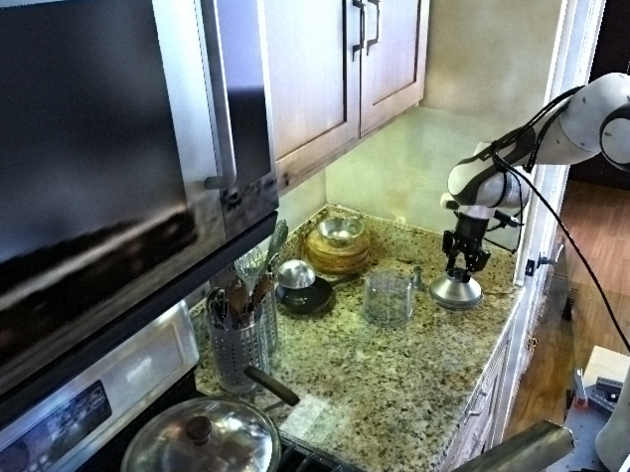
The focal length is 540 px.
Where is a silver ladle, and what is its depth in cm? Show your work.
Position in the image: (285, 274)
Edges: (294, 260), (294, 289)
Apparent size = 289 - 260 = 29 px
Physical size ~ 6.6 cm
Depth = focal length * physical size / apparent size = 540 * 6.6 / 29 = 122.9 cm
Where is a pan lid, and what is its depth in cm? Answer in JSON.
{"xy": [210, 467], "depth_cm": 89.6}
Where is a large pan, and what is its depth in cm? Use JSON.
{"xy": [261, 381], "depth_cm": 106.0}
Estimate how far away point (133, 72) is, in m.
0.528
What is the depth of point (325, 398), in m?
1.194
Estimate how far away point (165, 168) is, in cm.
59.5
